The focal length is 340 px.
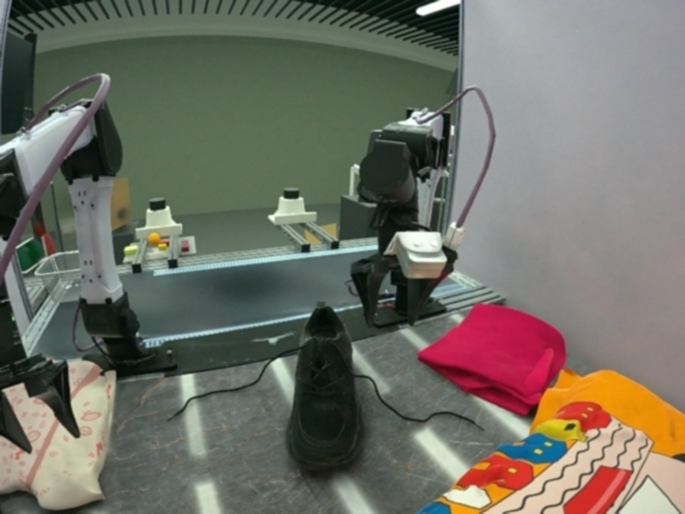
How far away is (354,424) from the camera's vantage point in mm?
406

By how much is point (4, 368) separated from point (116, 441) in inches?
10.57

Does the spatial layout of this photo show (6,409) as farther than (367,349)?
No

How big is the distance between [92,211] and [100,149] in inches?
3.64

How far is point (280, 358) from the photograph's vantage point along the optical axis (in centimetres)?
59.5

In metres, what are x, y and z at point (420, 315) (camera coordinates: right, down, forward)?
(0.178, 0.133, 0.746)

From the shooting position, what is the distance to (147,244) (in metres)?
1.107

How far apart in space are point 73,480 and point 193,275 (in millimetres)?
702

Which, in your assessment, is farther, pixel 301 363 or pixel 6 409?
pixel 301 363

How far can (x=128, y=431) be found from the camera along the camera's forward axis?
0.380 m

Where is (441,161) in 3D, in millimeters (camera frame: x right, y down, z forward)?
(210, -203, 671)

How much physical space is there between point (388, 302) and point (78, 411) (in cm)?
69.9

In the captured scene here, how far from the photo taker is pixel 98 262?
0.414m

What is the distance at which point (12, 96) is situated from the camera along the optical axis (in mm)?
506

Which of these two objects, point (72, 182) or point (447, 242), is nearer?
point (447, 242)

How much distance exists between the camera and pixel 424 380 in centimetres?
55.1

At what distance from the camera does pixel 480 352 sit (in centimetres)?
58.1
